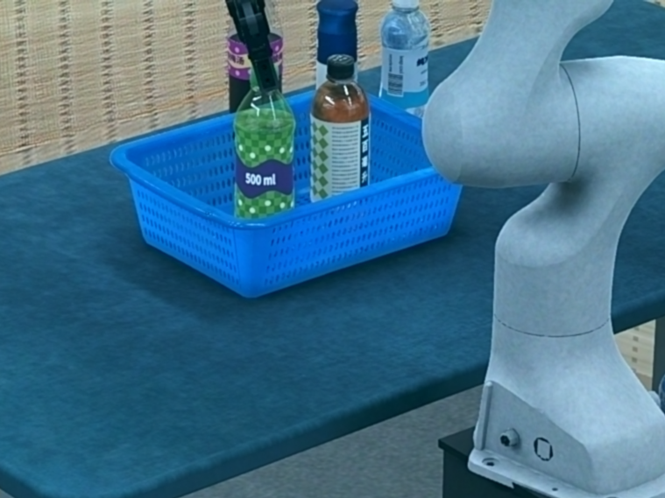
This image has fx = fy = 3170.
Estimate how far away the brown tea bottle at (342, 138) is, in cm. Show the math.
Real size ~ 6.4 cm
Edge pixels: (311, 138), (369, 138)
Apparent size = 369 - 311 = 58 px
Distance = focal length * real size / apparent size = 3170 * 6.4 / 58 = 349.8 cm
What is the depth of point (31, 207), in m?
3.58
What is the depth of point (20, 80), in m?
4.33
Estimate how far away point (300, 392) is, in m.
3.16
